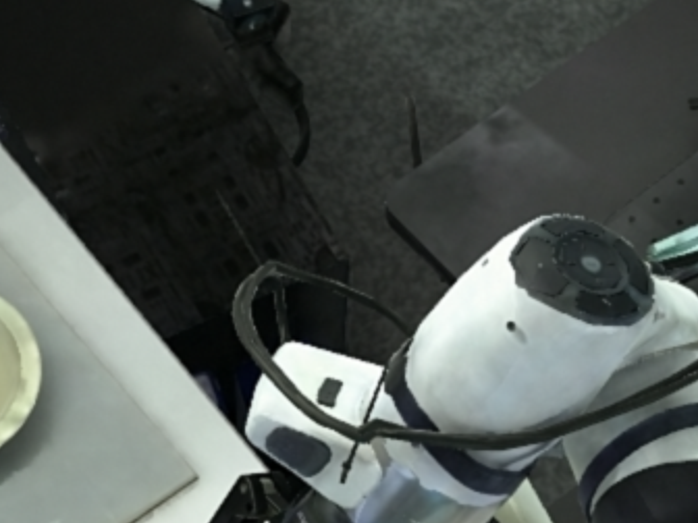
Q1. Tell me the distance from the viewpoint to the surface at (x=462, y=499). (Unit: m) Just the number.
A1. 1.55

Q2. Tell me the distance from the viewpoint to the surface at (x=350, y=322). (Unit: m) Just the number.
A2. 3.16

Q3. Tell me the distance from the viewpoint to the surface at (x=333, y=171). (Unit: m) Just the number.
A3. 3.37

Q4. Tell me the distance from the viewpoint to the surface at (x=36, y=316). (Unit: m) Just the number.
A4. 2.41

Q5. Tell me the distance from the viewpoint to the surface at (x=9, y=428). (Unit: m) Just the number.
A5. 2.32

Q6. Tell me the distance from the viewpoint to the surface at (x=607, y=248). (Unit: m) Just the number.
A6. 1.52

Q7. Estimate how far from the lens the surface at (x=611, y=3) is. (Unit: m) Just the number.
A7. 3.49

